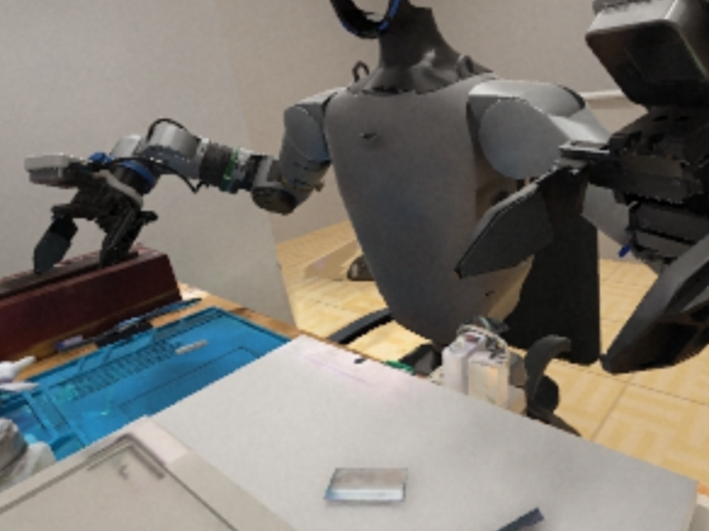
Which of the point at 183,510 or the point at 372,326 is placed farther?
the point at 372,326

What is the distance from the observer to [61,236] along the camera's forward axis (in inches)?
27.80

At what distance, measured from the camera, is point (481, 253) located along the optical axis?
192mm

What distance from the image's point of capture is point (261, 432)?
0.986ft

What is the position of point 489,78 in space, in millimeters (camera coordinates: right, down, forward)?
(127, -172, 400)

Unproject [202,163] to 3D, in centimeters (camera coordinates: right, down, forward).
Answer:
(-18.1, -14.3, 71.1)

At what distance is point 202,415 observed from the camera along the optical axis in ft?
1.097

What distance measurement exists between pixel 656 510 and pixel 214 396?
0.896 feet

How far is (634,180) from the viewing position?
0.549ft

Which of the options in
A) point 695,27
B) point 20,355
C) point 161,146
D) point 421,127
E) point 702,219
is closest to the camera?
point 695,27

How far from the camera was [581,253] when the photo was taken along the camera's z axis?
863 mm

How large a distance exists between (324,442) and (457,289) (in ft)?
0.789

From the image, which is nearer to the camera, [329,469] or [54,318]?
[329,469]

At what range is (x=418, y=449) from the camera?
249 millimetres

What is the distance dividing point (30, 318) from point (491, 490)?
74.4cm

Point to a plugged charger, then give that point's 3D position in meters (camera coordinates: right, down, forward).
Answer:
[462,369], at (0.102, 0.090, 0.406)

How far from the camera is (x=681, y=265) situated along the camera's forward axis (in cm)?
11.0

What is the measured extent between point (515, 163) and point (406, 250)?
161 mm
